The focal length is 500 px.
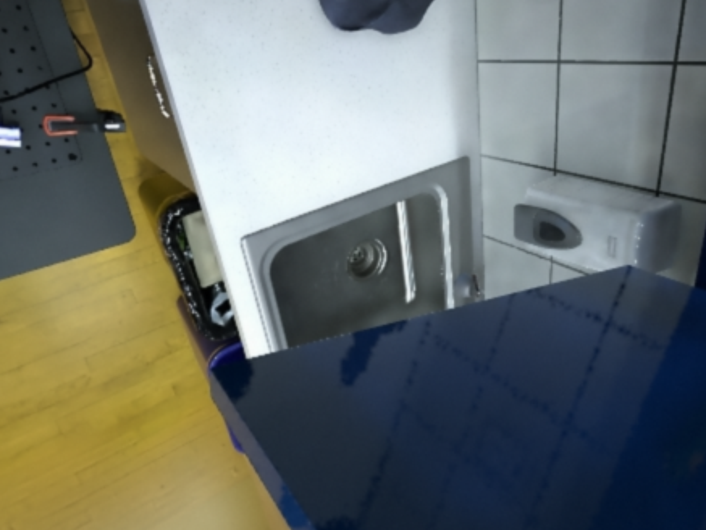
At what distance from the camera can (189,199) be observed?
1184mm

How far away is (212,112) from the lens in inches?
31.22

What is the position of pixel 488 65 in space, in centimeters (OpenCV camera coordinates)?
(27.9, -41.0, 102.2)

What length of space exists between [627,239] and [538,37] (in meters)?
0.399

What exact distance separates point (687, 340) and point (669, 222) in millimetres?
540

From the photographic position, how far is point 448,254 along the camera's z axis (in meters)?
1.187

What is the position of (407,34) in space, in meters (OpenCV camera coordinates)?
(0.103, -0.433, 0.938)

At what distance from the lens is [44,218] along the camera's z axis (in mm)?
784

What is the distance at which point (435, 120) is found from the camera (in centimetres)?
103.9

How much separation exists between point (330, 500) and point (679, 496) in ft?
0.486

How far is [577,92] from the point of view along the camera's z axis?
878 mm

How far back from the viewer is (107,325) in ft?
5.502

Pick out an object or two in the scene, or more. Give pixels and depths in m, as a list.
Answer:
- low cabinet door [128, 78]: 1.179 m
- dispenser [525, 222]: 0.944 m

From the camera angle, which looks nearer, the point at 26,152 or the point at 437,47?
the point at 26,152

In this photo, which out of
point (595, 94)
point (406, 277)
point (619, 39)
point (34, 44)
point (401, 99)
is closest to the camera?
point (34, 44)

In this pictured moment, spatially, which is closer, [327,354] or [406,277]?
[327,354]

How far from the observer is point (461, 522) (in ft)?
0.631

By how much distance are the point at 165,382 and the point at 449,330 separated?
173.5cm
